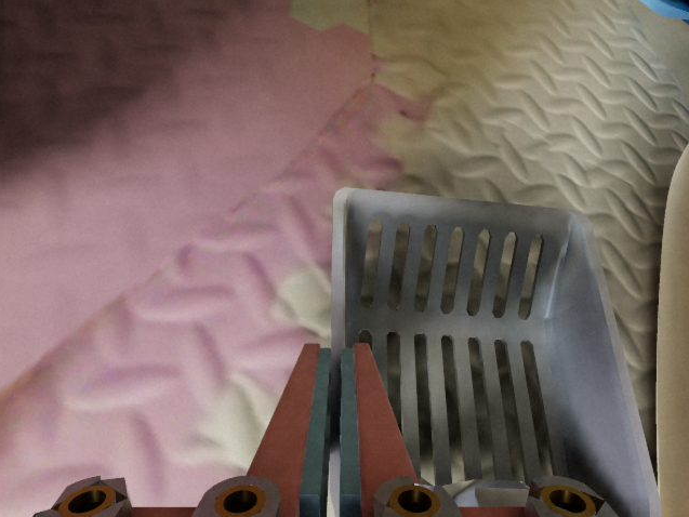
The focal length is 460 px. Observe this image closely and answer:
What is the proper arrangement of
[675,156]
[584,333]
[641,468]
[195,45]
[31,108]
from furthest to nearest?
[675,156], [195,45], [31,108], [584,333], [641,468]

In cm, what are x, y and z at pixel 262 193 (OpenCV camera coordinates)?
(-3.2, -2.6, 18.1)

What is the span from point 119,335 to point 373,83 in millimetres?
164

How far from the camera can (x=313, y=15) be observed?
24.6cm

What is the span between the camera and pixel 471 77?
0.252 metres

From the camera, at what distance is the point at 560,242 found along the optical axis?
0.155m

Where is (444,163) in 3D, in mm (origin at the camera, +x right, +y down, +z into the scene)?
(46, -44, 214)

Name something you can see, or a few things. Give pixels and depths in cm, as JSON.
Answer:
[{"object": "grey litter scoop", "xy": [595, 451], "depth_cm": 13.1}]

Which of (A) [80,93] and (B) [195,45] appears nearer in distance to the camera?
(A) [80,93]

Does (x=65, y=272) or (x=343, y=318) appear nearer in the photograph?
(x=343, y=318)

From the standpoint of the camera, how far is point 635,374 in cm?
18.1

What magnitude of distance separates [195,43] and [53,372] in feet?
0.510

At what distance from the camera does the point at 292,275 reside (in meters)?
0.167

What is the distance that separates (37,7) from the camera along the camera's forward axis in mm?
201

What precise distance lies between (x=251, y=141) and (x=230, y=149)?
10mm

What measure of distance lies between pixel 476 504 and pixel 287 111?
167 millimetres

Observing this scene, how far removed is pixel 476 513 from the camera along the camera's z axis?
0.060m

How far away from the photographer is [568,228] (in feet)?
0.505
